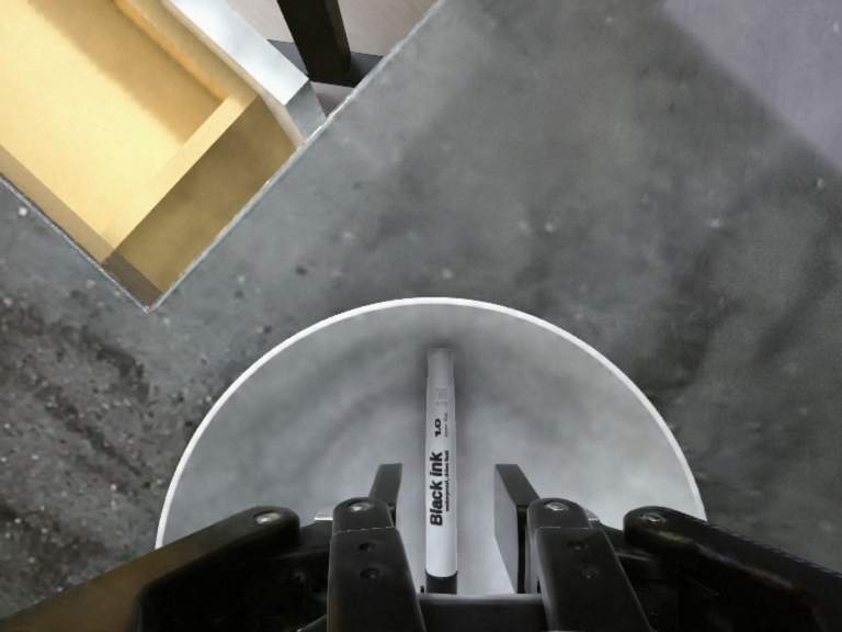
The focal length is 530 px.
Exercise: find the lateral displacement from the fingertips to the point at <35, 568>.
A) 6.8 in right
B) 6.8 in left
B
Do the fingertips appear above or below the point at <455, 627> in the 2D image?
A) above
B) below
A
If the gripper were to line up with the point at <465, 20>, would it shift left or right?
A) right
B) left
A
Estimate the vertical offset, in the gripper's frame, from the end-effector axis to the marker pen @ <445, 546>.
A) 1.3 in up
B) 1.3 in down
B
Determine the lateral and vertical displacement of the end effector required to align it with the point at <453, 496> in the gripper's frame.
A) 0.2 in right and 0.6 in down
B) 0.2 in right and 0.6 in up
A
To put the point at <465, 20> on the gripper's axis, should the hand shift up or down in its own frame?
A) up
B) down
A
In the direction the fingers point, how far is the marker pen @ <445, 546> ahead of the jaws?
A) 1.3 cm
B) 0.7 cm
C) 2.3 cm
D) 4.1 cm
D
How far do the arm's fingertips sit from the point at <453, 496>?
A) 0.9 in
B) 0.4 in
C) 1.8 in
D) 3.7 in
C
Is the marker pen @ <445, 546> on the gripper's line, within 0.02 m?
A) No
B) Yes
A
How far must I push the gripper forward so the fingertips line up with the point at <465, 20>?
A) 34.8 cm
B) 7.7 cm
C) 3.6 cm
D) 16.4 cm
B
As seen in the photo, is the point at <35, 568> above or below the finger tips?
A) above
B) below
B
